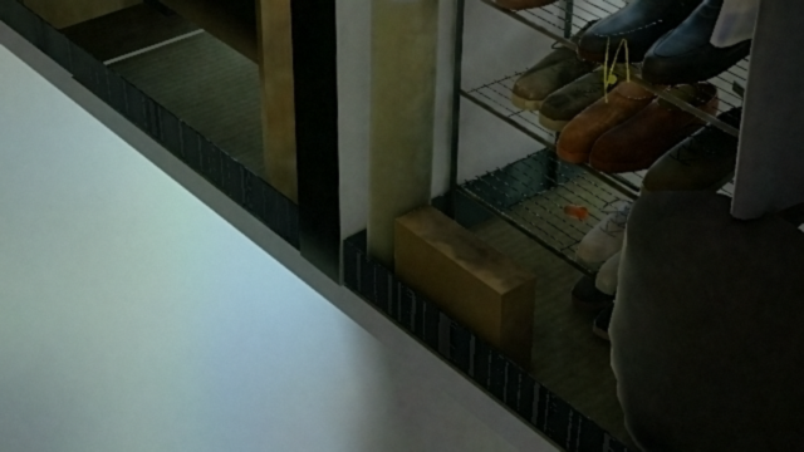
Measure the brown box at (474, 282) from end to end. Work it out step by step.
Real size ≈ 30.2 cm
Endpoints: (394, 224), (533, 325)
Apparent size = sqrt((533 - 394)^2 + (325 - 224)^2) = 172 px
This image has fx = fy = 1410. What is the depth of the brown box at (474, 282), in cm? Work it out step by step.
Distance = focal length * real size / apparent size = 1410 * 30.2 / 172 = 247.6 cm
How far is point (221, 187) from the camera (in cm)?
291.8
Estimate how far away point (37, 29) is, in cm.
338.2
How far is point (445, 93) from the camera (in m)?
2.601
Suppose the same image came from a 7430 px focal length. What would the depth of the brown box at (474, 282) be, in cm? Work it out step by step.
Distance = focal length * real size / apparent size = 7430 * 30.2 / 172 = 1304.6 cm
